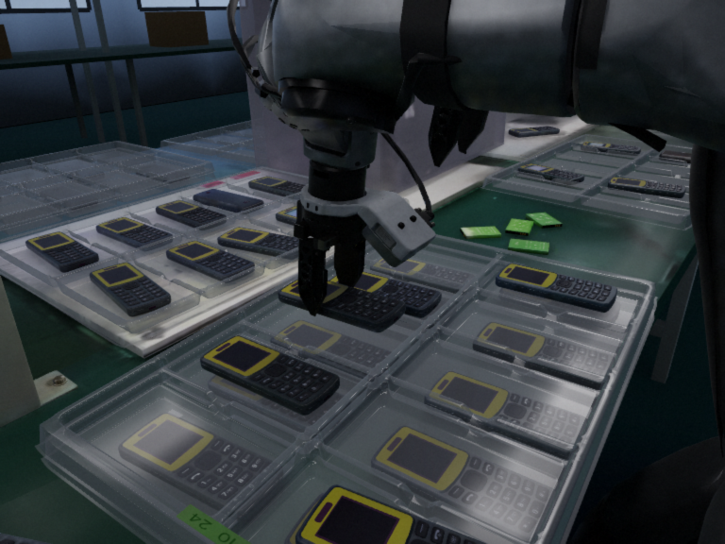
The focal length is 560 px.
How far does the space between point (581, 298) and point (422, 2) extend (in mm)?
444

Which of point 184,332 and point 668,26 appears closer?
point 668,26

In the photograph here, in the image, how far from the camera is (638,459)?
1427 mm

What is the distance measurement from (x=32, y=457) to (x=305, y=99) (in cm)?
35.5

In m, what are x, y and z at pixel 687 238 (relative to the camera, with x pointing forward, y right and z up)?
(0.796, 0.464, 0.048)

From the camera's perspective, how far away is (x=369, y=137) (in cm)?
44.3

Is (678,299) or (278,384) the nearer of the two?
(278,384)

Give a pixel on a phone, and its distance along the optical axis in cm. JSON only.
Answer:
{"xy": [338, 304], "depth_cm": 51.5}

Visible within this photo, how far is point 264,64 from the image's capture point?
0.314 metres

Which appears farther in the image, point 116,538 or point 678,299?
point 678,299

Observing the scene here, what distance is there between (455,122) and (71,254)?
499 mm

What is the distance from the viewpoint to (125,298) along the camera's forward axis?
591mm

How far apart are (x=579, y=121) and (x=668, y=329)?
0.667 metres

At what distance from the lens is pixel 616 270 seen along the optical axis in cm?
70.4

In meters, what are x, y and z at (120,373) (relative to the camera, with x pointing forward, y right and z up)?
(0.517, -0.224, -0.094)

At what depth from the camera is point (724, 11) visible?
0.160 m

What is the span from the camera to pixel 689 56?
0.167 metres

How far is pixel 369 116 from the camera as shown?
25.4 cm
